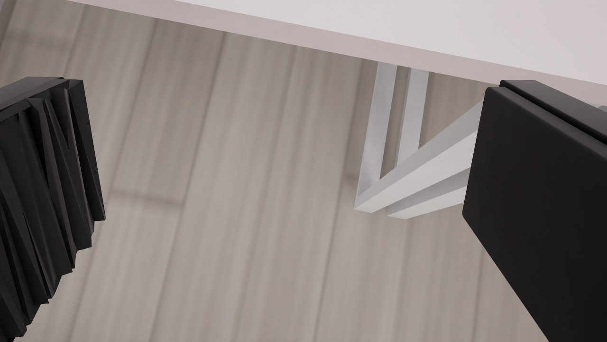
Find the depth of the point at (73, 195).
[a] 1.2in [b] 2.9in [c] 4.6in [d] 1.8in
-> [b] 2.9in
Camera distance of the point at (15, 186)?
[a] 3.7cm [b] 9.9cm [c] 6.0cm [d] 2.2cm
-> [c] 6.0cm
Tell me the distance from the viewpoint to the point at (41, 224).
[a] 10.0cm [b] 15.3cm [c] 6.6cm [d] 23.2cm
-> [c] 6.6cm
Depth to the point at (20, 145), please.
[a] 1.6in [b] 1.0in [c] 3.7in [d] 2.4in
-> [d] 2.4in
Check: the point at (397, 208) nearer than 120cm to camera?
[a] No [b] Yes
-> [b] Yes
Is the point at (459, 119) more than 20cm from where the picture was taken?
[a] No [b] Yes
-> [b] Yes
